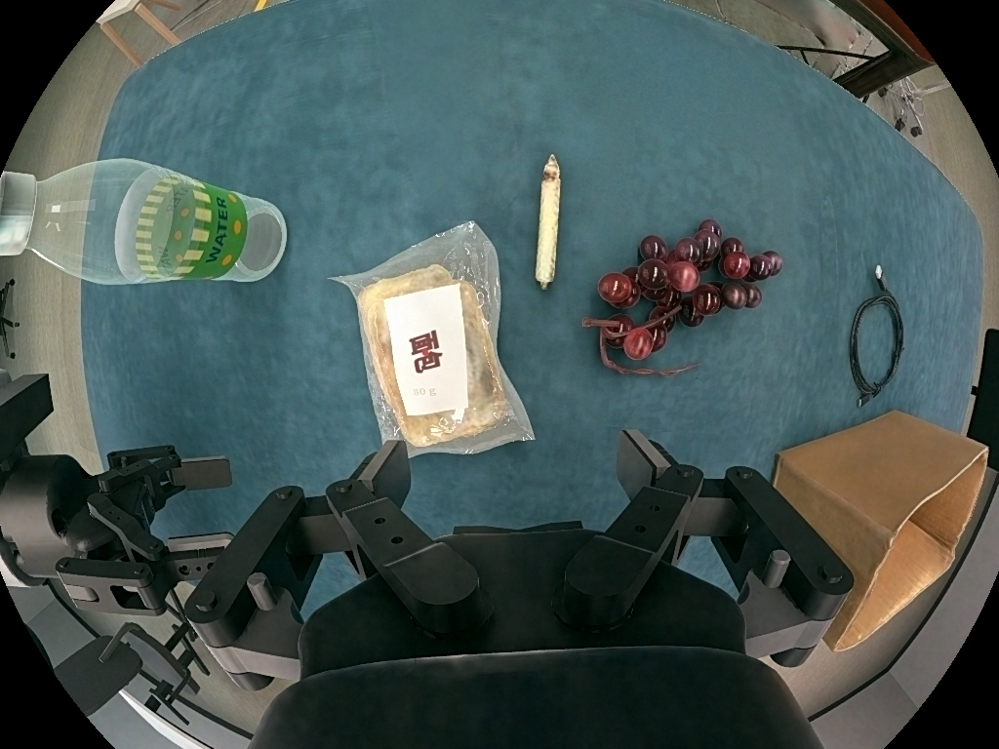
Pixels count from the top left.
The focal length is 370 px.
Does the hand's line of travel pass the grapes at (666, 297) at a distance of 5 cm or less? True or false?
false
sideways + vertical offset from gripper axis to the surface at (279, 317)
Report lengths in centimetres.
left: 18.1 cm / up: 5.3 cm
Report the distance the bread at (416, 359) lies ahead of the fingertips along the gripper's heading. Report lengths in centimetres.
6.7 cm
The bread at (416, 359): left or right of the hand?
left
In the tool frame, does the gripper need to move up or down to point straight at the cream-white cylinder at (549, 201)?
up
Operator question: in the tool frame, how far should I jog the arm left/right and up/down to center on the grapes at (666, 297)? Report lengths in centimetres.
right: 10.8 cm / up: 6.5 cm
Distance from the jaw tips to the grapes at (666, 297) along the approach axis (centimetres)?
9.9 cm
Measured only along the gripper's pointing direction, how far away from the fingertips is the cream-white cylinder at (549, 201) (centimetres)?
10.5 cm
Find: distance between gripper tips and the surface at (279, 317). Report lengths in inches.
8.8 in
